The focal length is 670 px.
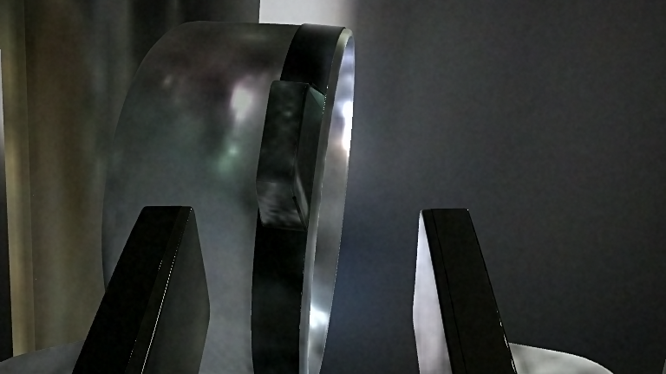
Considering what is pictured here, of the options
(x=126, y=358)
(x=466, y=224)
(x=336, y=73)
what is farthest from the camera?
(x=336, y=73)

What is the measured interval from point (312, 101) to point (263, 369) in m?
0.08

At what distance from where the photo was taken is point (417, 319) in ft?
0.33

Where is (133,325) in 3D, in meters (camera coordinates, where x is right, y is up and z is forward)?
(-0.022, -0.015, 0.074)

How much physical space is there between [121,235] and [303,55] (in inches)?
2.70

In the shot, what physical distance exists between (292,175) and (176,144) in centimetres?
3.9

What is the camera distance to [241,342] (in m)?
0.18

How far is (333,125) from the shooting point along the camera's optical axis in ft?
0.90

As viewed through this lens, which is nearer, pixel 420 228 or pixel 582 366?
pixel 582 366

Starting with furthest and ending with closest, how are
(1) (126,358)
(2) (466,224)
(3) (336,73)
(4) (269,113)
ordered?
(3) (336,73) → (4) (269,113) → (2) (466,224) → (1) (126,358)

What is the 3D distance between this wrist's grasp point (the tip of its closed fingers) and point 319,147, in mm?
72

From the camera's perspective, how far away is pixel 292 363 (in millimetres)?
183

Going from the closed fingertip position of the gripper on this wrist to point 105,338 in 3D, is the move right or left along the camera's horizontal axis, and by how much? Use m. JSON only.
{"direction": "left", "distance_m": 0.021}

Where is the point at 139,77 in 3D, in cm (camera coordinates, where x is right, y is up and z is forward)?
(-5.4, 3.0, 18.6)

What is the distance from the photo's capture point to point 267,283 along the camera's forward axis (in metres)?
0.17

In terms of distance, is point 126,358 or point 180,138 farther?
point 180,138

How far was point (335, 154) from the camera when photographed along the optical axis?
0.28 metres

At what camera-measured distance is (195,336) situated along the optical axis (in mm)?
94

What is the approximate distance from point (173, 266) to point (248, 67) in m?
0.11

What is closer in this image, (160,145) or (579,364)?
(579,364)

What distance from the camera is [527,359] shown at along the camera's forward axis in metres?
0.07

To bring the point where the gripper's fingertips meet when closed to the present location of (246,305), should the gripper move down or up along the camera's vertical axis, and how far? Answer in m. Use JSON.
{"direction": "down", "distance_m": 0.020}

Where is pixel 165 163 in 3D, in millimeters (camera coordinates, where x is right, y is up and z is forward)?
(-43, 6, 173)

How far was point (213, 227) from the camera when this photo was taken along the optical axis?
0.559 ft

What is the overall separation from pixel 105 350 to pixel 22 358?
0.41 inches

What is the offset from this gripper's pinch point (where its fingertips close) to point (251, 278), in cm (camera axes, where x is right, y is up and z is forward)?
(-1.7, -1.2, 7.0)

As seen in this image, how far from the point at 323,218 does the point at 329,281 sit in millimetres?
27
